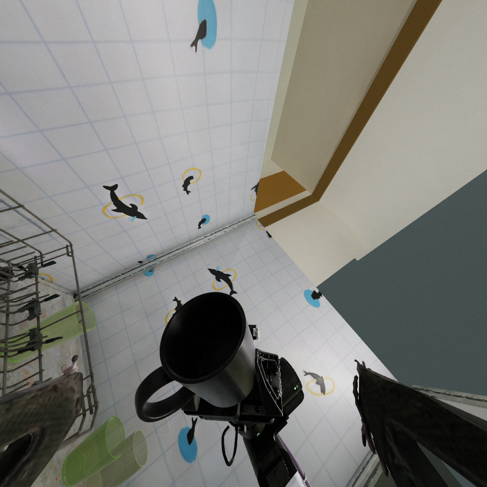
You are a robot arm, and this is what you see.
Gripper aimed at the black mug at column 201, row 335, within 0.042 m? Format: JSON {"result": false}
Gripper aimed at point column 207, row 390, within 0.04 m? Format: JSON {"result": false}
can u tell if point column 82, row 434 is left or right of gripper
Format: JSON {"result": "left"}
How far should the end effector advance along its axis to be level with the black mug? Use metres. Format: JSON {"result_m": 0.159}
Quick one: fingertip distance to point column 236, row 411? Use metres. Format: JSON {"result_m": 0.213}
